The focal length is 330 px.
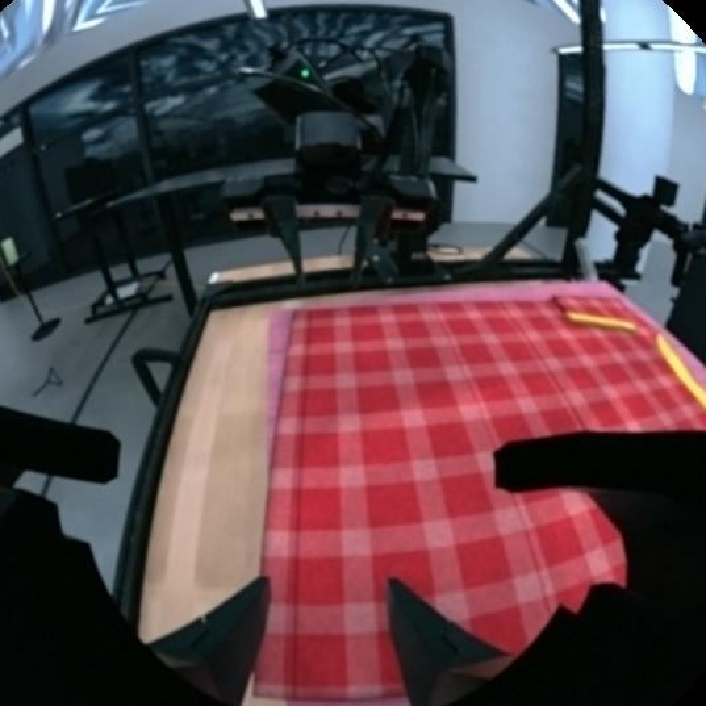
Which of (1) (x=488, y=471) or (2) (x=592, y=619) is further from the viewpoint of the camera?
(1) (x=488, y=471)

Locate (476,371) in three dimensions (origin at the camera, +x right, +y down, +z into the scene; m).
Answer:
(0.095, 0.014, 0.244)

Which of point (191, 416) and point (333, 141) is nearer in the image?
point (333, 141)

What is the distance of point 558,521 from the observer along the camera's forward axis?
14.4cm

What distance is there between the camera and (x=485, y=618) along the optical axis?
0.360ft

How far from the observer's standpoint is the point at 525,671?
0.029ft

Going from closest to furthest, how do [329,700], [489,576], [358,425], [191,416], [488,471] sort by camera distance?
[329,700] < [489,576] < [488,471] < [358,425] < [191,416]

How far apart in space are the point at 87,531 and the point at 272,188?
1563 millimetres

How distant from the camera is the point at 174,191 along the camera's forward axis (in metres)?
1.225

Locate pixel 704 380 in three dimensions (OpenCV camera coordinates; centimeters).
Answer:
(38.9, 2.8, 22.0)

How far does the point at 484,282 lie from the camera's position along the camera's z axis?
1.942 ft

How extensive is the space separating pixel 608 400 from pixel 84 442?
29.6 centimetres

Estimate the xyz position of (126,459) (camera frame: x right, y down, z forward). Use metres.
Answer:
(-1.080, 0.511, 1.281)

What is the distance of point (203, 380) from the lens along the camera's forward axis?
40.0 cm

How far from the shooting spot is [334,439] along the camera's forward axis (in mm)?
199

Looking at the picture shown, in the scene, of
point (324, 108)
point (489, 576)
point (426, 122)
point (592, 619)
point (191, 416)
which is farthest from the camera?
point (426, 122)

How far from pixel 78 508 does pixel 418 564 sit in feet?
5.510

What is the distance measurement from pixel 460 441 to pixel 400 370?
0.075 m

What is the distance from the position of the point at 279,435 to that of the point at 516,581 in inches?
6.35

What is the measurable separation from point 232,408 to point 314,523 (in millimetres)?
240

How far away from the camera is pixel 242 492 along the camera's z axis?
0.277 meters

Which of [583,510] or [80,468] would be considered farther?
[583,510]

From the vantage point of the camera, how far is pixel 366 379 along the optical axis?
0.795 feet
